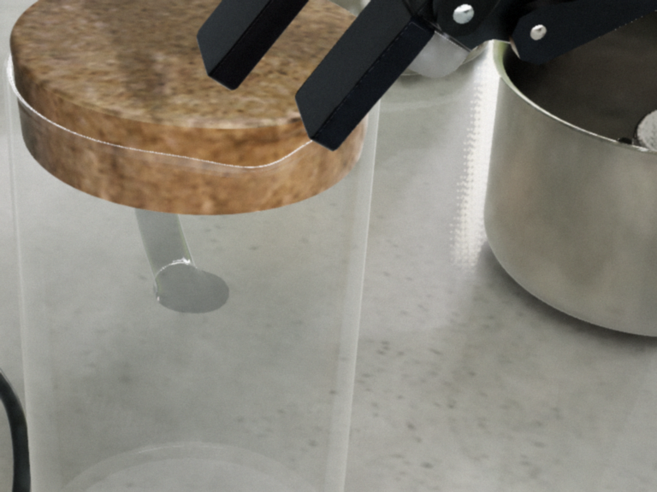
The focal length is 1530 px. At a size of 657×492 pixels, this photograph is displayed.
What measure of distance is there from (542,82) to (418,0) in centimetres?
45.6

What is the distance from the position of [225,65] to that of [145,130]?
92mm

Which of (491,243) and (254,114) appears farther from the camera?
(491,243)

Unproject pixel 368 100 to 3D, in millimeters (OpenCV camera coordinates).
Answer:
(9, -33, 342)

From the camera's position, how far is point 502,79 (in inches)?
27.16

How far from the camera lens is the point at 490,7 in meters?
0.332

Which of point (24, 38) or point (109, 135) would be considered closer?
point (109, 135)

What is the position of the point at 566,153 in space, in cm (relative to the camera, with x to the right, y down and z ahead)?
(10.4, -4.0, 66.9)

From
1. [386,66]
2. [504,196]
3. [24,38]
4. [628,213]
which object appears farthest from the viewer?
[504,196]

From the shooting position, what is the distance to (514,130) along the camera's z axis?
0.696 meters

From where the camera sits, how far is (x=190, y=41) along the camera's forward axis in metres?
0.457

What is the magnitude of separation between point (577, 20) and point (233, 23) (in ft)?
0.249

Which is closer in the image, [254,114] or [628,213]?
[254,114]

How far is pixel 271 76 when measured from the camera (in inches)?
17.35

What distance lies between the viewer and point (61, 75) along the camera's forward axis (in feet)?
1.422

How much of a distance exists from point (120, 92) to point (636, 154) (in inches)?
11.48

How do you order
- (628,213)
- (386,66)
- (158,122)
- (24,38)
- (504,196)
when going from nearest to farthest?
1. (386,66)
2. (158,122)
3. (24,38)
4. (628,213)
5. (504,196)

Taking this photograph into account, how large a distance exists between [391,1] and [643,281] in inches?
14.42

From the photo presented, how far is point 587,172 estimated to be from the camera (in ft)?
2.183

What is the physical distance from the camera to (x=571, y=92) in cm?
79.8

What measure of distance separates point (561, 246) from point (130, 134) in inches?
12.47

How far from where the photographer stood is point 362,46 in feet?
1.132

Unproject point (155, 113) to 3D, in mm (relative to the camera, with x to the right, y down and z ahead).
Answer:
(-47, -36, 418)
